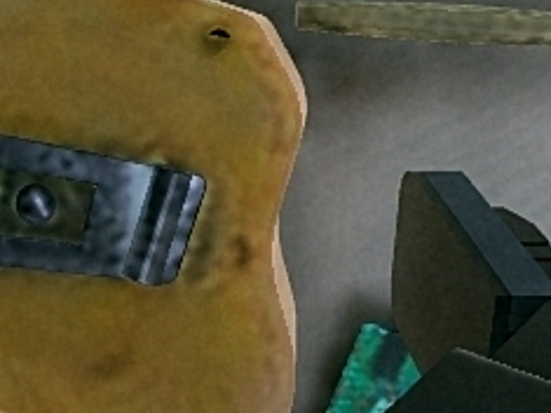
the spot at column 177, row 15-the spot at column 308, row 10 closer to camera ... The spot at column 177, row 15.
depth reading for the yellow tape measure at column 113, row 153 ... 14.2 centimetres.
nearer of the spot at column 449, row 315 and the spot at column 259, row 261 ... The spot at column 449, row 315.
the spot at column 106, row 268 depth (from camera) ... 14.4 centimetres.
